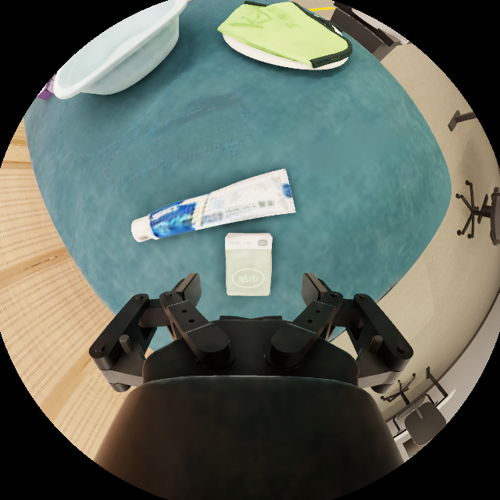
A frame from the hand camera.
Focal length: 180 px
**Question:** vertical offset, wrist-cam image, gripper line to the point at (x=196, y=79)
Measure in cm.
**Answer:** up by 25.7 cm

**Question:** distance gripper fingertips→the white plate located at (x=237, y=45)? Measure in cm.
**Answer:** 31.3 cm

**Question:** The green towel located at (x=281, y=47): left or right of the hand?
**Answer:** right

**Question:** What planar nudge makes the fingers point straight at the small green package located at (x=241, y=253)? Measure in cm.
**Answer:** left by 1.1 cm; up by 0.9 cm

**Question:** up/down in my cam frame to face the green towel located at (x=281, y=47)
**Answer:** up

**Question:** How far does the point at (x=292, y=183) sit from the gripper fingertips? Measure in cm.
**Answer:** 13.0 cm

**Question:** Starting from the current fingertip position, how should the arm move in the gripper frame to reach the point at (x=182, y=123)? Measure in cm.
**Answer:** left by 9.1 cm; up by 17.9 cm; forward by 8.0 cm

